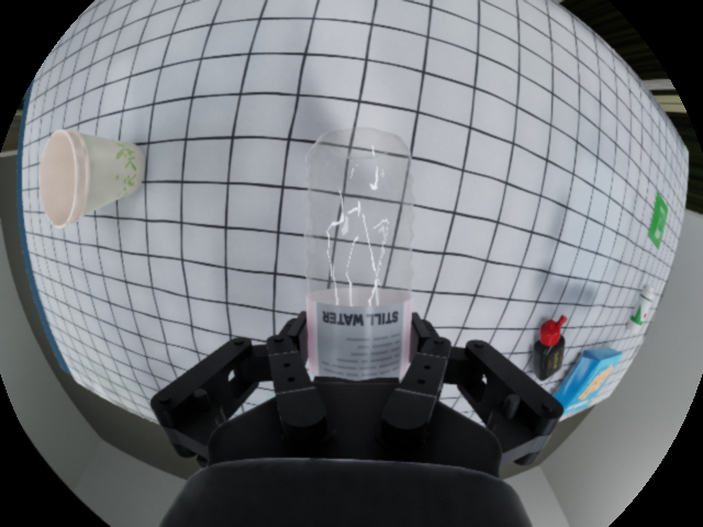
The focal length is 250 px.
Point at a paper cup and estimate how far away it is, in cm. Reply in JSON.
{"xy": [86, 158], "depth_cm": 9.2}
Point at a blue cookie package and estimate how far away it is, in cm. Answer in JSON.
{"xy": [597, 362], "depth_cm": 24.9}
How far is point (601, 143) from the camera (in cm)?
17.3
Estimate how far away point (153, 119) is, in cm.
15.5
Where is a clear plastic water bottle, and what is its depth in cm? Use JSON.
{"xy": [370, 227], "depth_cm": 11.0}
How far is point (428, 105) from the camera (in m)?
0.169
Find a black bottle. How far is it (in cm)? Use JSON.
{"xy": [543, 355], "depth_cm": 24.0}
